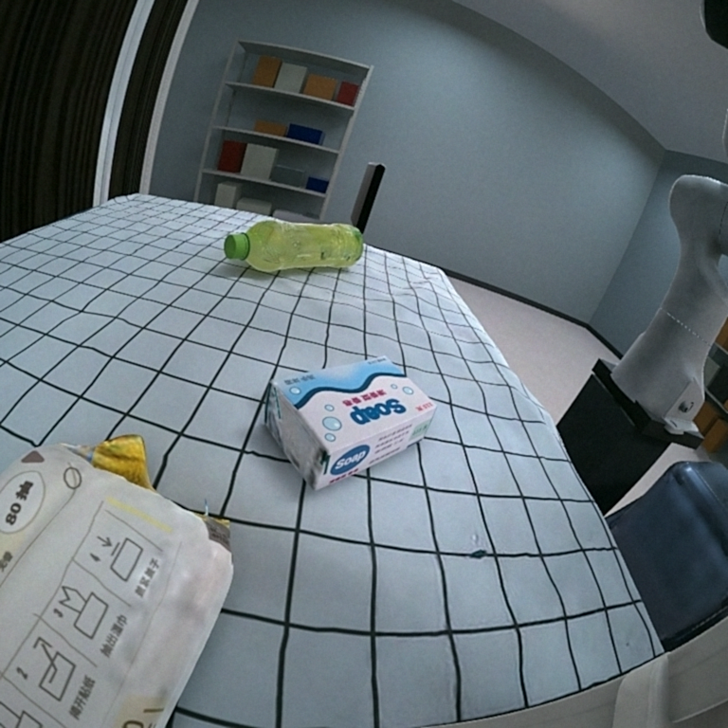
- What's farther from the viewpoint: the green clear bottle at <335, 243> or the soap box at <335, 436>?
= green clear bottle
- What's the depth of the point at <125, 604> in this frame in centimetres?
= 6.7
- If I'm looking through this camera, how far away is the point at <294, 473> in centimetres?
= 19.2
